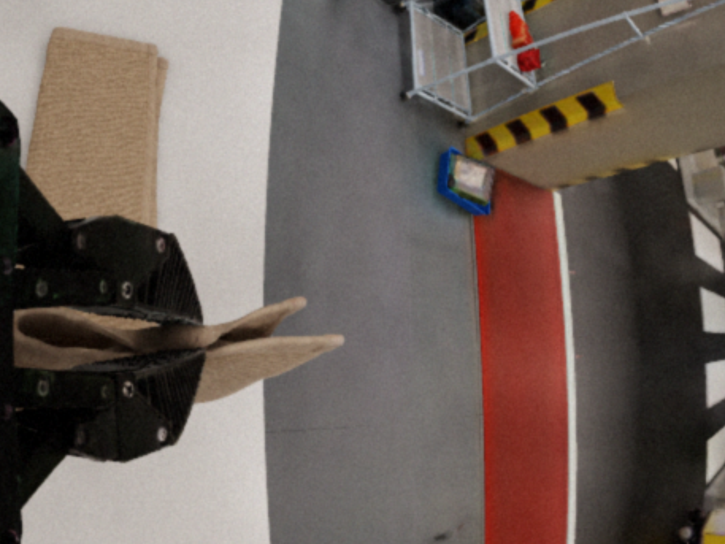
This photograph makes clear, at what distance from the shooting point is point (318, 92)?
183.5cm

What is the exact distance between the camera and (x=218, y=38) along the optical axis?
0.68 metres

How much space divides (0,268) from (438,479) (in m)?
2.04

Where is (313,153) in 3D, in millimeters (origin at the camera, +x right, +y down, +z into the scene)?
(-177, -425, 1775)

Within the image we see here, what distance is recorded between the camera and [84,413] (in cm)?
11.2

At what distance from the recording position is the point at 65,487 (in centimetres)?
46.3

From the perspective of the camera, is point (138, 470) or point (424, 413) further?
point (424, 413)

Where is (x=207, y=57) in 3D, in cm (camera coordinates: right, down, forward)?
(-22.6, -30.9, 66.4)

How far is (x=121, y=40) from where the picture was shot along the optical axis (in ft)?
1.88

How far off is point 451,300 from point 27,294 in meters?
2.08

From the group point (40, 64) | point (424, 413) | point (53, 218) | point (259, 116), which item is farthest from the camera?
point (424, 413)

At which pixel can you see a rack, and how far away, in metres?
[497,43], 1.848 metres

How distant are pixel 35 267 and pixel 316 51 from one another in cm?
196.8

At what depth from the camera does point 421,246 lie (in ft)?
6.73

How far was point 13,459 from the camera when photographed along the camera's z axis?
67 millimetres

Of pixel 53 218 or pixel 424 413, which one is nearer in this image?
pixel 53 218

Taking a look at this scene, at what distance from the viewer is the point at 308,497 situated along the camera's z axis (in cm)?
151.9

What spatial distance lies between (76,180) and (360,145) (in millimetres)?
1492
